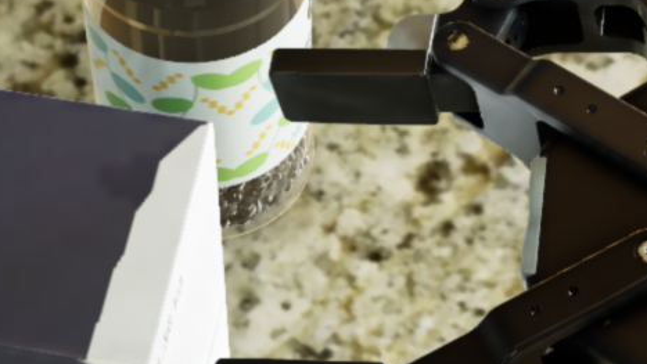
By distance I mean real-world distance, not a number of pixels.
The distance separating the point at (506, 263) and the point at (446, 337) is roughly 1.3 in.
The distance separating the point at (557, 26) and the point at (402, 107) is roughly 1.7 in.
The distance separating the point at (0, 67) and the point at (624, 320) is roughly 13.6 in.
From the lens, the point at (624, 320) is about 19.6 in away.
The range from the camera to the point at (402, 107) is 21.9 in.
